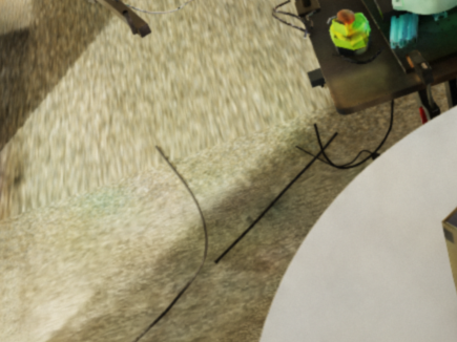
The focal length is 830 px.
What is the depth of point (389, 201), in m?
1.535
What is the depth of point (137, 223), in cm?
273.0
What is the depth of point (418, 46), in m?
1.787
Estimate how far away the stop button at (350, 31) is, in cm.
184.4
